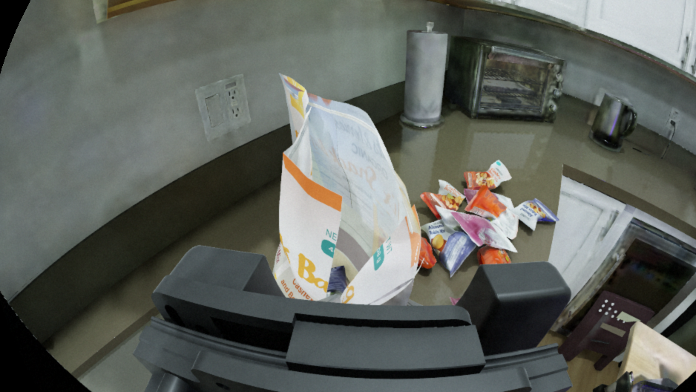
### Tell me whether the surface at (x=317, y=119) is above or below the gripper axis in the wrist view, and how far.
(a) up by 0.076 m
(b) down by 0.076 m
a

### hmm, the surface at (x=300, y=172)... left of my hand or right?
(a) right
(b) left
b

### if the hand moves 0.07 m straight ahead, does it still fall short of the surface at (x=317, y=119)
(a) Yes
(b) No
a

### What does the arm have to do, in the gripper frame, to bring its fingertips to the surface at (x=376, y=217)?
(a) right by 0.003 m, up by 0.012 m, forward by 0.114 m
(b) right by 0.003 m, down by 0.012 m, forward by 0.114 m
b

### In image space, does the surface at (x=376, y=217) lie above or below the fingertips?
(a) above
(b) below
a

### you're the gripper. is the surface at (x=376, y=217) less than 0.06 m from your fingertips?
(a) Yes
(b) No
b

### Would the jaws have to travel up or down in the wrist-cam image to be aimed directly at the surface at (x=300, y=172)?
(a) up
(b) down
a

